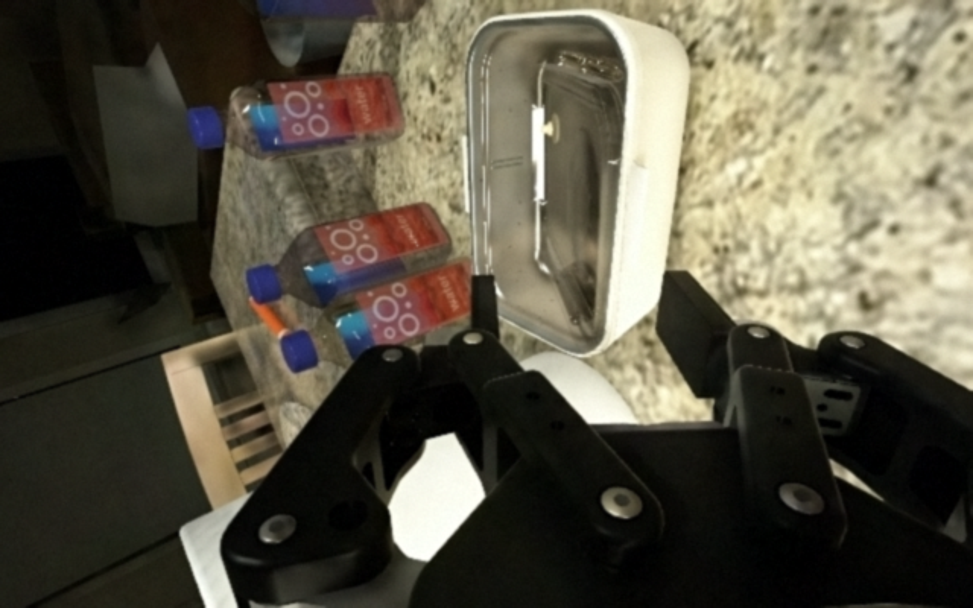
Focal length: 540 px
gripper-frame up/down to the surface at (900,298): 28 mm down
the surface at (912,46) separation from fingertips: 172 mm
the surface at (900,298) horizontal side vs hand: right
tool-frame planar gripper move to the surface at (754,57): 101 mm to the right, 67 mm up
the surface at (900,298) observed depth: 236 mm
